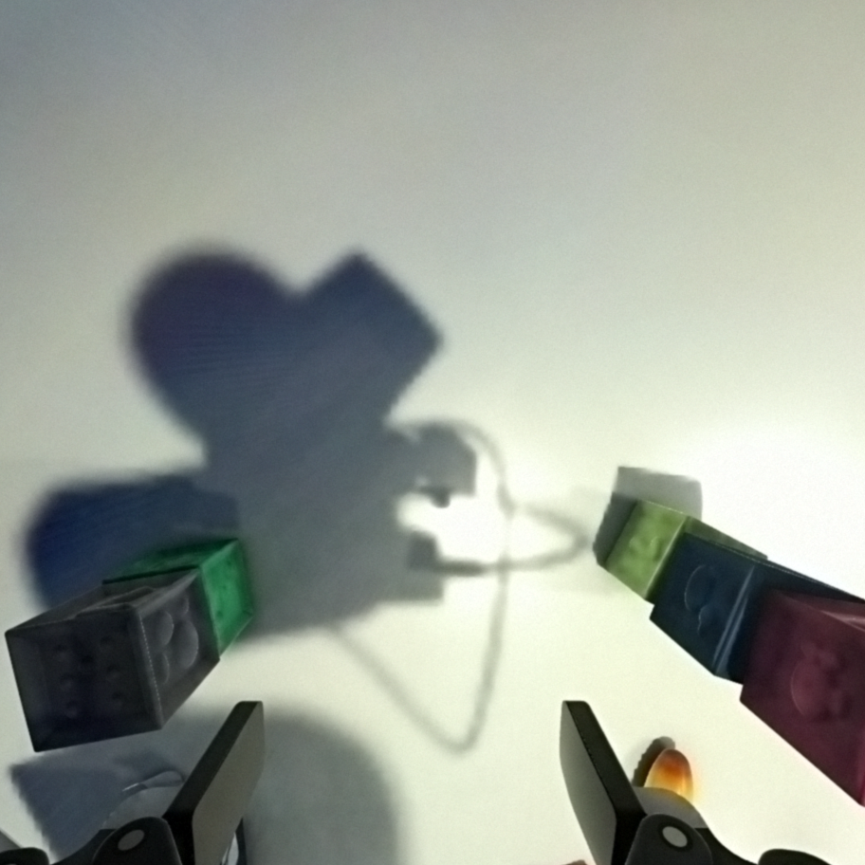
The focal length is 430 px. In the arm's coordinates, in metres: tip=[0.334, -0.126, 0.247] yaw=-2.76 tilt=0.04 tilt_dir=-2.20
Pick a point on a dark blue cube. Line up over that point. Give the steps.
Dark blue cube: at (708, 588)
Going straight down, the gripper lands at: (416, 554)
Error right in the image ≈ 0.143 m
Error up in the image ≈ 0.007 m (measured parallel to the ground, though from here the point appears below the landing spot)
Image right, in the arm's axes = (cos(yaw), sin(yaw)) = (cos(-2.76), sin(-2.76)) = (-0.928, -0.372)
Image up, in the arm's axes = (-sin(yaw), cos(yaw)) = (0.372, -0.928)
Move = error right × image right + error up × image up = 0.143 × (-0.928, -0.372) + 0.007 × (0.372, -0.928) = (-0.130, -0.060) m
New position = tip + move = (0.334, -0.126) + (-0.130, -0.060) = (0.204, -0.186) m
Length of the move = √((-0.130)² + (-0.060)²) = 0.143 m
Lined up to begin with (within 0.02 m)? 0.143 ≥ 0.02, so no
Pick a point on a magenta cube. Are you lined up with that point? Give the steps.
Magenta cube: at (827, 662)
Going straight down, the gripper lands at: (416, 554)
Error right in the image ≈ 0.150 m
Error up in the image ≈ 0.001 m
Image right, in the arm's axes = (cos(yaw), sin(yaw)) = (cos(-2.76), sin(-2.76)) = (-0.928, -0.372)
Image up, in the arm's axes = (-sin(yaw), cos(yaw)) = (0.372, -0.928)
Move = error right × image right + error up × image up = 0.150 × (-0.928, -0.372) + 0.001 × (0.372, -0.928) = (-0.139, -0.057) m
New position = tip + move = (0.334, -0.126) + (-0.139, -0.057) = (0.195, -0.183) m
Length of the move = √((-0.139)² + (-0.057)²) = 0.150 m
Lined up (within 0.02 m)? 0.150 ≥ 0.02, so no
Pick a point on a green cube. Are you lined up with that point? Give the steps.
Green cube: at (221, 577)
Going straight down, the gripper lands at: (416, 554)
Error right in the image ≈ -0.118 m
Error up in the image ≈ -0.004 m
Image right, in the arm's axes = (cos(yaw), sin(yaw)) = (cos(-2.76), sin(-2.76)) = (-0.928, -0.372)
Image up, in the arm's axes = (-sin(yaw), cos(yaw)) = (0.372, -0.928)
Move = error right × image right + error up × image up = -0.118 × (-0.928, -0.372) + (-0.004) × (0.372, -0.928) = (0.108, 0.048) m
New position = tip + move = (0.334, -0.126) + (0.108, 0.048) = (0.442, -0.078) m
Length of the move = √(0.108² + 0.048²) = 0.118 m
Lined up (within 0.02 m)? 0.118 ≥ 0.02, so no
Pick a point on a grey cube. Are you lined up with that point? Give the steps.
Grey cube: at (109, 681)
Going straight down, the gripper lands at: (416, 554)
Error right in the image ≈ -0.133 m
Error up in the image ≈ -0.022 m
Image right, in the arm's axes = (cos(yaw), sin(yaw)) = (cos(-2.76), sin(-2.76)) = (-0.928, -0.372)
Image up, in the arm's axes = (-sin(yaw), cos(yaw)) = (0.372, -0.928)
Move = error right × image right + error up × image up = -0.133 × (-0.928, -0.372) + (-0.022) × (0.372, -0.928) = (0.115, 0.070) m
New position = tip + move = (0.334, -0.126) + (0.115, 0.070) = (0.449, -0.056) m
Length of the move = √(0.115² + 0.070²) = 0.135 m
Lined up (within 0.02 m)? 0.135 ≥ 0.02, so no
